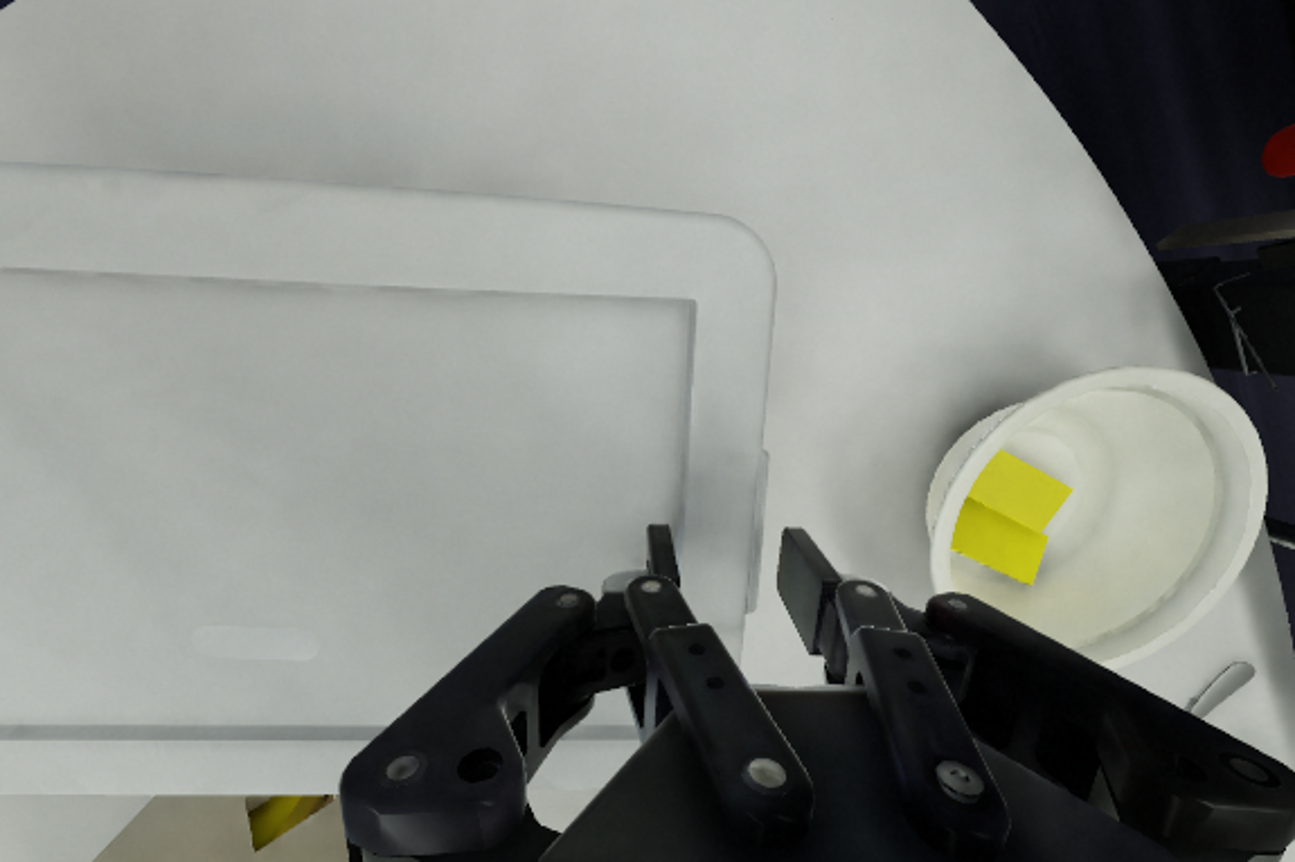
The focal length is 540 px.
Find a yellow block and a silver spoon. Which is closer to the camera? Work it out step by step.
Yellow block: pixel (1001, 485), depth ≈ 29.1 cm
Silver spoon: pixel (1215, 696), depth ≈ 35.3 cm
Depths: 29.1 < 35.3
Closer to the camera: yellow block
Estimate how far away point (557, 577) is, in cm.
18.2
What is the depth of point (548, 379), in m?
0.164
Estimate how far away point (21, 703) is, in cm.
18.6
